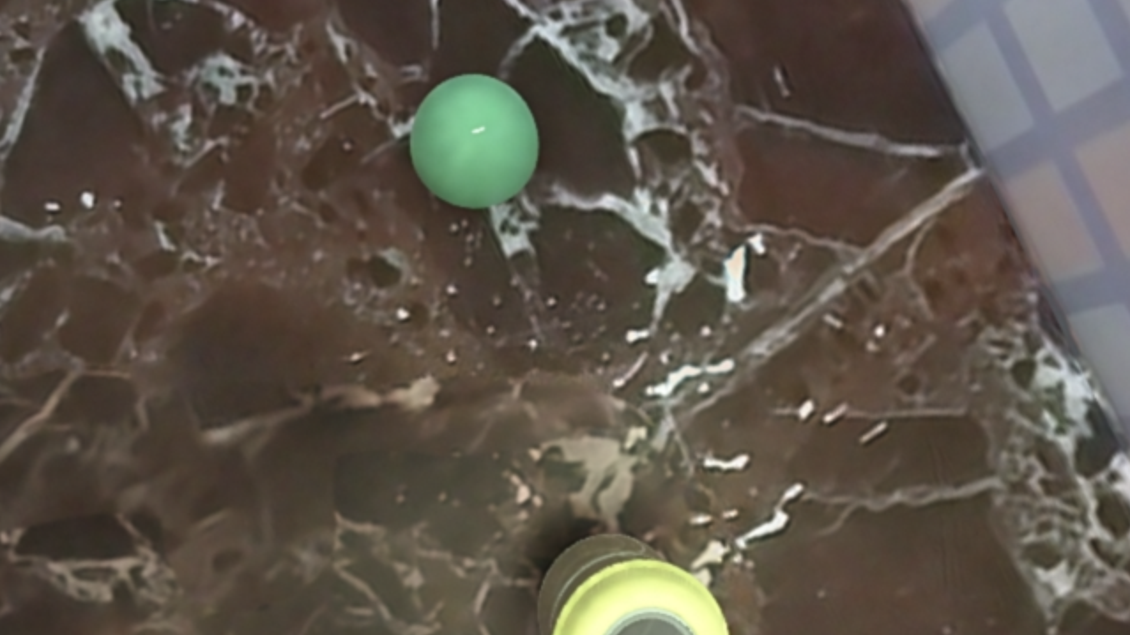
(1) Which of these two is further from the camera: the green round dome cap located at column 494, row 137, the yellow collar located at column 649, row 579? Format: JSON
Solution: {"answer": "green round dome cap"}
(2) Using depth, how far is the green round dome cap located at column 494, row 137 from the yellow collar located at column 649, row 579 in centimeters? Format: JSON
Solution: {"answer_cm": 20.0}
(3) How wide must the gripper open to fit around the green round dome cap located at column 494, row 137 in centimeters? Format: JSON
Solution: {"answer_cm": 5.7}
